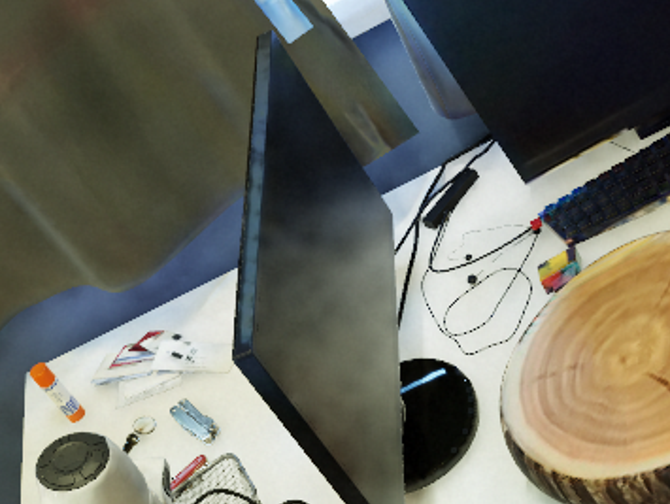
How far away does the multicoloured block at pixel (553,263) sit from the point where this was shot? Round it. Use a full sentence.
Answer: The estimated depth of the multicoloured block at pixel (553,263) from the camera is 1.9 metres.
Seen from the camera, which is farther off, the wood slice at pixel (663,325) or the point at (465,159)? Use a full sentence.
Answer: Out of the wood slice at pixel (663,325) and the point at (465,159), the one further from the camera is the point at (465,159).
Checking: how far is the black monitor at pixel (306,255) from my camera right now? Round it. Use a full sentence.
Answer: The camera sees the black monitor at pixel (306,255) at a depth of 1.6 metres.
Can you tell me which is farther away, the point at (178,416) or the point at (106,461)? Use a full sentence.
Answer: Of the point at (178,416) and the point at (106,461), the more remote from the camera is the point at (178,416).
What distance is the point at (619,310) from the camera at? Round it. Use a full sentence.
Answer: The point at (619,310) sits 1.7 metres from the camera.
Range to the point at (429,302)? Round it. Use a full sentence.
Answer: The distance from the camera to the point at (429,302) comes out to 2.0 metres.
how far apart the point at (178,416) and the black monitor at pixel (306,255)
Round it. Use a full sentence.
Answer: Measured in 3D, the distance from the point at (178,416) to the black monitor at pixel (306,255) is 0.5 metres.
